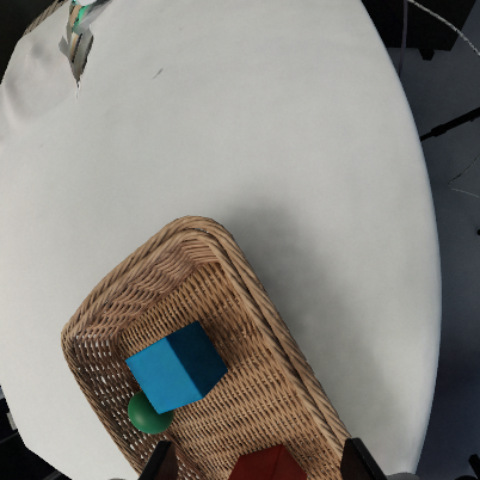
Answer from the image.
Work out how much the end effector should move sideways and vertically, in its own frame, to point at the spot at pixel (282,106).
Right 1 inch, up 9 inches

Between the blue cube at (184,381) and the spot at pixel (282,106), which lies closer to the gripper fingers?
The blue cube at (184,381)

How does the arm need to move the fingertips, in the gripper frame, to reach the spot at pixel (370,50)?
Right 4 inches, up 11 inches, forward 2 inches

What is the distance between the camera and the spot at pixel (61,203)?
11 inches

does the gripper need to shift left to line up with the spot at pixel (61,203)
Yes

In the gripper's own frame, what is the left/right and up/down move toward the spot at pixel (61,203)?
Left 10 inches, up 6 inches

